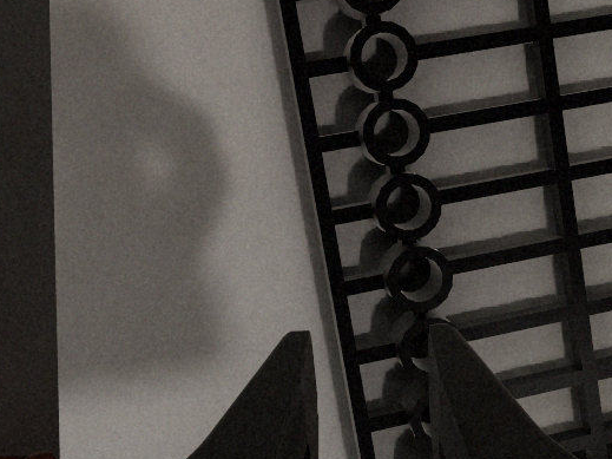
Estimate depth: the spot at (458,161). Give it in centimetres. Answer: 18.6
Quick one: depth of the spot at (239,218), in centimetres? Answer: 18.3
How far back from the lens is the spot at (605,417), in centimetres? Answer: 19.6
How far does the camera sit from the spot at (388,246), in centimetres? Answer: 18.7
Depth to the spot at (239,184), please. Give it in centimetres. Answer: 18.2
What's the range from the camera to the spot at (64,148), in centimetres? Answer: 17.8
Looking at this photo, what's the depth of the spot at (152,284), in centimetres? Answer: 18.3
